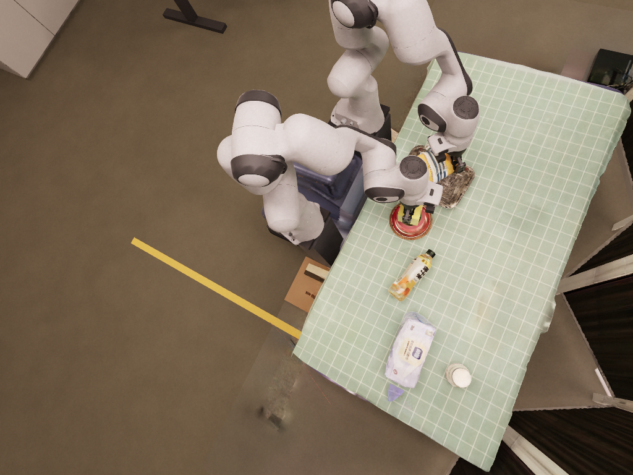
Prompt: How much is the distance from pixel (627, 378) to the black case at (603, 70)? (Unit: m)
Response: 1.66 meters.

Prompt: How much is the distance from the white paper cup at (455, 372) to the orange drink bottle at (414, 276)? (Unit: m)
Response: 0.32 meters.

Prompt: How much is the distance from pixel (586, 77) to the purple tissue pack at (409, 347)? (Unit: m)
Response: 2.01 meters.

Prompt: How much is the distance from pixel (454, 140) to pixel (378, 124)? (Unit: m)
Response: 0.42 meters.

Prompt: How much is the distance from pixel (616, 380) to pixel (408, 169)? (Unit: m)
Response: 1.32 meters.

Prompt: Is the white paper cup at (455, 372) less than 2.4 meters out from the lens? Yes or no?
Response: Yes.

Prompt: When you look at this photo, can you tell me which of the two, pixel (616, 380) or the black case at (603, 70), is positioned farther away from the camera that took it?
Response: The black case at (603, 70).

